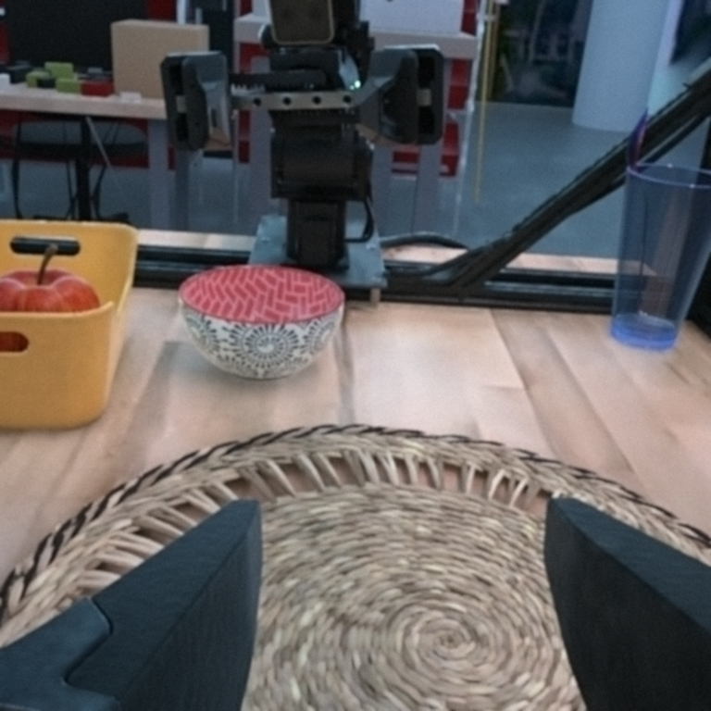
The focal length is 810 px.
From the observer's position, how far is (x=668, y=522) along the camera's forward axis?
450 mm

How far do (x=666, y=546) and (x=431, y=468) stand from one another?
0.396 meters

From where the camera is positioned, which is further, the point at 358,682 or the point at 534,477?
the point at 534,477

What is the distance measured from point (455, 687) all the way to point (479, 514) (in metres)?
0.126

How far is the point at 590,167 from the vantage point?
717 millimetres

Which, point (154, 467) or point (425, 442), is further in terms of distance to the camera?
point (425, 442)

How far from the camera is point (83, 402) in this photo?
498 mm

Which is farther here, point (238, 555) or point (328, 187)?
point (328, 187)

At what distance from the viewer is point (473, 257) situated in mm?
739

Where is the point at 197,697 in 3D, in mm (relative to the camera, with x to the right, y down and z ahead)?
(-15, 32, 77)

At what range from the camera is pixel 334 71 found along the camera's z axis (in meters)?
0.546

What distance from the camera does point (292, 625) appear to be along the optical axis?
14.14 inches

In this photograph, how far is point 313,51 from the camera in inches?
21.70

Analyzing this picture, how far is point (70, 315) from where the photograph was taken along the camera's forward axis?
46.1 centimetres

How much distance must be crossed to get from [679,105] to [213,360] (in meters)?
0.447

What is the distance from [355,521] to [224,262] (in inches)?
16.61

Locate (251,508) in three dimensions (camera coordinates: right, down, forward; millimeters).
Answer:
(-13, 19, 102)
